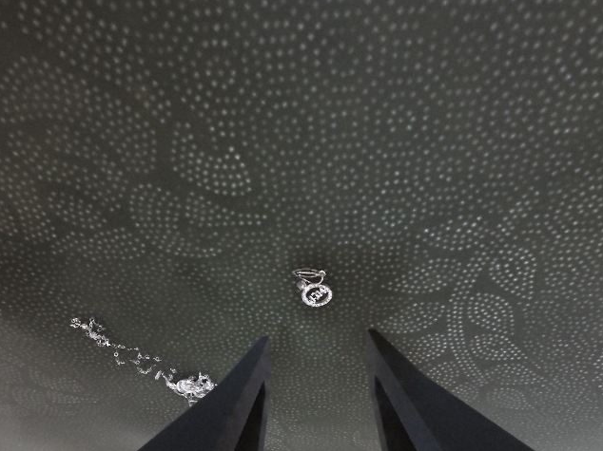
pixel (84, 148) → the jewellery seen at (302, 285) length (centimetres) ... 9
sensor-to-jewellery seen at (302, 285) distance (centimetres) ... 12
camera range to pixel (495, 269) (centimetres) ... 12
